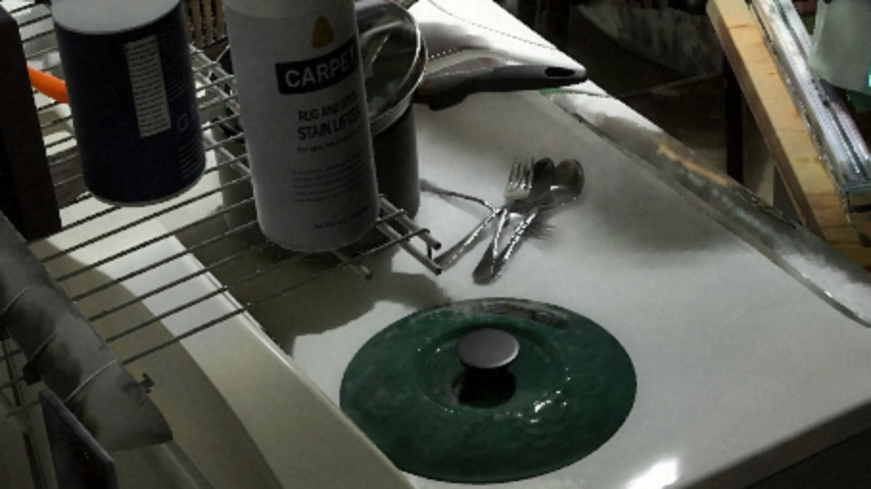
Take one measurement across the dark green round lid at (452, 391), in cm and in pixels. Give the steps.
True size ≈ 24.2 cm
Edges: (340, 391), (636, 391)
Size in the image = 636 − 340 = 296 px
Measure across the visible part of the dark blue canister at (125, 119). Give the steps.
True size ≈ 8.4 cm
Edges: (72, 130), (199, 105)
Size in the image = √((199 − 72)² + (130 − 105)²) = 129 px
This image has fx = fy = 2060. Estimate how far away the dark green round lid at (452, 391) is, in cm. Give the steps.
Distance = focal length × true size ÷ size in the image = 2060 × 24.2 ÷ 296 = 168.4 cm
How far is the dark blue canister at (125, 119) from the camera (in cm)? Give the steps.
Distance = focal length × true size ÷ size in the image = 2060 × 8.4 ÷ 129 = 134.1 cm
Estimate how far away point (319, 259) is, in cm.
184.9
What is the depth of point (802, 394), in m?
1.657
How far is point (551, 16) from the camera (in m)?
3.684
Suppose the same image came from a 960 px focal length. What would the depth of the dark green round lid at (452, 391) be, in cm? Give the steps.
Distance = focal length × true size ÷ size in the image = 960 × 24.2 ÷ 296 = 78.5 cm
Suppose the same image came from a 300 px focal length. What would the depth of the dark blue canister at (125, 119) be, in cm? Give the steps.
Distance = focal length × true size ÷ size in the image = 300 × 8.4 ÷ 129 = 19.5 cm
